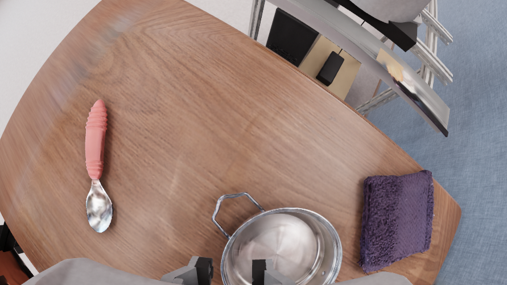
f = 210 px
Q: Find the gripper displacement, left-right and up-down in the camera view, that aligns it with the spoon. Use centimetres.
A: left 13.0 cm / up 8.1 cm
Q: how far ahead of the gripper tips is the purple folded towel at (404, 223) along its axis
Use centimetres.
A: 3.6 cm
Q: For a student exercise: find the displacement, in the gripper frame, from the fingertips to the surface at (153, 37). Use centimetres.
A: left 9.8 cm / up 20.7 cm / forward 6.2 cm
Q: Shift needed to aim at the surface at (48, 224), excluding any forward motion (centimetres)?
A: left 21.3 cm / down 1.0 cm
Q: Is the tool tip left of the purple folded towel? Answer yes or no.
A: yes
Q: Determine the axial distance between the fingertips and the spoon. Use centimetres.
A: 1.7 cm
